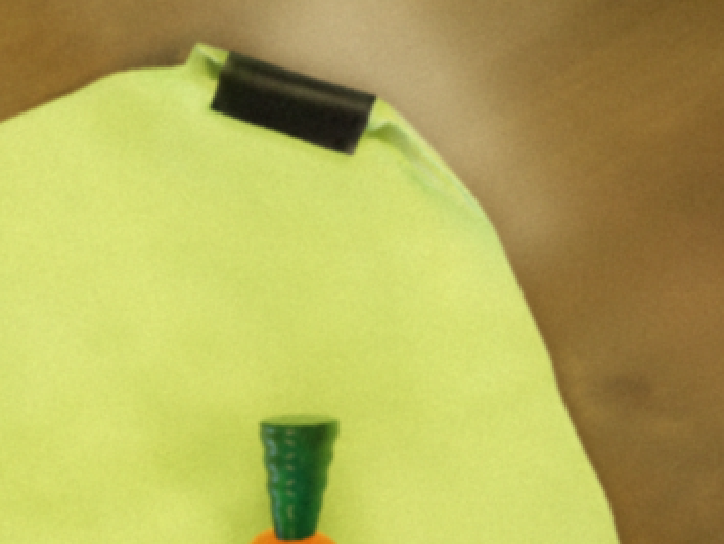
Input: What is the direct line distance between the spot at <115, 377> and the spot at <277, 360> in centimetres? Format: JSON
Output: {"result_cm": 5.3}
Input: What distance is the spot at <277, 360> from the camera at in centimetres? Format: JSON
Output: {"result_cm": 19.2}
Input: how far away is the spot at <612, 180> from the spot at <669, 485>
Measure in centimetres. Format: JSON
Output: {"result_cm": 10.0}
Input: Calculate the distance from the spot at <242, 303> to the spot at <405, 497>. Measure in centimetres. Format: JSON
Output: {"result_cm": 8.2}
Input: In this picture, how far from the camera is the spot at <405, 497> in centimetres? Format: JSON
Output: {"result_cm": 18.9}
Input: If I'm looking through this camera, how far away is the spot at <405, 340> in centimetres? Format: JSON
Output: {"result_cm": 19.6}
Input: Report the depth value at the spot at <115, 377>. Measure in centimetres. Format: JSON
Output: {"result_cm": 18.7}
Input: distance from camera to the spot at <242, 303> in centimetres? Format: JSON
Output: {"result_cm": 19.4}
